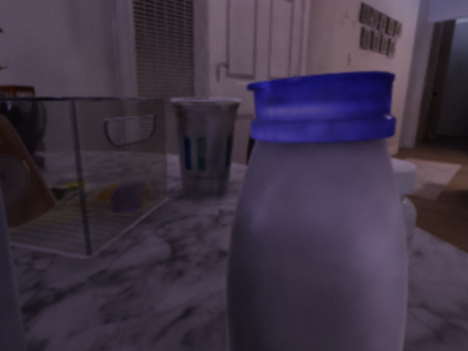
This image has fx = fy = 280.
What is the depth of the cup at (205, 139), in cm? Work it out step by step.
True size ≈ 12.0 cm
Endpoints: (205, 103), (205, 194)
Apparent size = 194 - 103 = 91 px
Distance from the camera = focal length · true size / apparent size = 280 · 12.0 / 91 = 36.9 cm
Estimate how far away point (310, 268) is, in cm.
6.2
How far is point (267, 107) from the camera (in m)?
0.08
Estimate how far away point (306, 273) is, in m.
0.06
